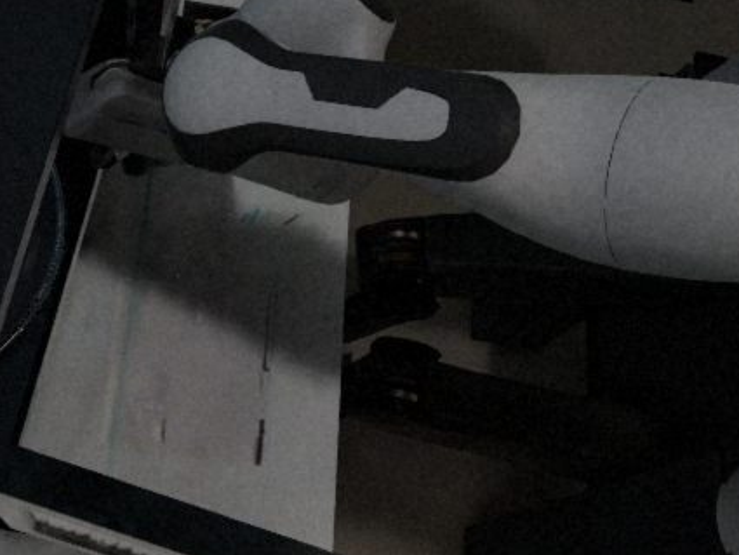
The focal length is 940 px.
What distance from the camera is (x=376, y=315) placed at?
1.29 meters

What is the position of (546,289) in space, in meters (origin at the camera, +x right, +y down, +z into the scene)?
(0.250, 0.017, 1.348)

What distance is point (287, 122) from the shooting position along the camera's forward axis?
0.57 m

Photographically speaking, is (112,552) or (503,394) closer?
(112,552)

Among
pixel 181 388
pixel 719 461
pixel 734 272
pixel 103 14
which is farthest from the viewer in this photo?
pixel 719 461

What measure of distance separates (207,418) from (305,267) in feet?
0.63

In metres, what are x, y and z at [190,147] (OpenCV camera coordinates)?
(-0.117, -0.085, 0.612)

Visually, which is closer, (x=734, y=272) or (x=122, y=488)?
(x=734, y=272)

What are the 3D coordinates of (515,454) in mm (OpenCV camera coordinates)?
(193, 235, 1257)

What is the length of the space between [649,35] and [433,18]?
53.2cm

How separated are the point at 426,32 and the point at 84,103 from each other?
1.47m

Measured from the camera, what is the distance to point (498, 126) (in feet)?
1.70

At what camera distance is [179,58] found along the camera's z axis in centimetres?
61.4

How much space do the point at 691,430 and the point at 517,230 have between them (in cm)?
78.6

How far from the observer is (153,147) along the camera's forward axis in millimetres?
798

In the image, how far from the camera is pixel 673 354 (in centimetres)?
143.1

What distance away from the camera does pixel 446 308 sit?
6.116 feet

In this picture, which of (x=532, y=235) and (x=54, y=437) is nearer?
(x=532, y=235)

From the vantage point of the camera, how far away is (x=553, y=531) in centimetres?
136.7

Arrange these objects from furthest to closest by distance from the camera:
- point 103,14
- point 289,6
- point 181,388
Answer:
point 181,388
point 103,14
point 289,6

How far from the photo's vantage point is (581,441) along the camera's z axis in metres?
1.21

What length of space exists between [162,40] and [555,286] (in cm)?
65.7

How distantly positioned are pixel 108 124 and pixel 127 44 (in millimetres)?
189
